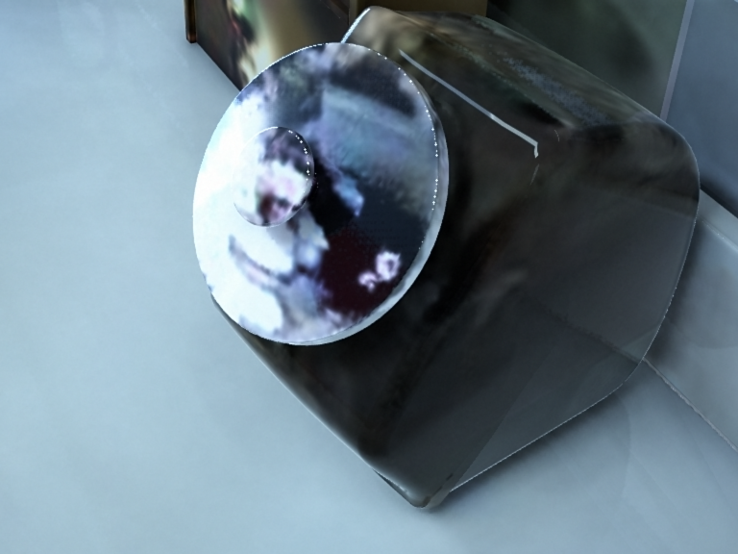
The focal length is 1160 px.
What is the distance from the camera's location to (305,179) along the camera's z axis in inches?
17.48

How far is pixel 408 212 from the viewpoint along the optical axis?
0.44 m

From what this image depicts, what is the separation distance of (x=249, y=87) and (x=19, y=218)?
0.26m

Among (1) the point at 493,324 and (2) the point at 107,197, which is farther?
(2) the point at 107,197

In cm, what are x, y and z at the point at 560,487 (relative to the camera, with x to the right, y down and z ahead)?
(9.2, 10.1, 55.6)

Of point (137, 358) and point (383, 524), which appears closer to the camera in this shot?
point (383, 524)

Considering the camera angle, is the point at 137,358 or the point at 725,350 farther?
the point at 137,358

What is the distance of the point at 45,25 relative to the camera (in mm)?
892

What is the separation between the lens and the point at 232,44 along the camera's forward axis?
81.3 cm

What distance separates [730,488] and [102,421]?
31.1 cm

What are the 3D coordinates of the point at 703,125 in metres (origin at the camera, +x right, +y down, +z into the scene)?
(0.163, -0.074, 0.559)

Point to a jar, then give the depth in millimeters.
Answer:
(455, 153), 466 millimeters

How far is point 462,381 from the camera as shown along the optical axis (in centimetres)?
48.6

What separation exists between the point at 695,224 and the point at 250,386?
0.783ft

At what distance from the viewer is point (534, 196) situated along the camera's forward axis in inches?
17.71

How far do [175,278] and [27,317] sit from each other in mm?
84

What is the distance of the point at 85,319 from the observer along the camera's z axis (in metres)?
0.64

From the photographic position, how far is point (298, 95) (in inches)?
19.00
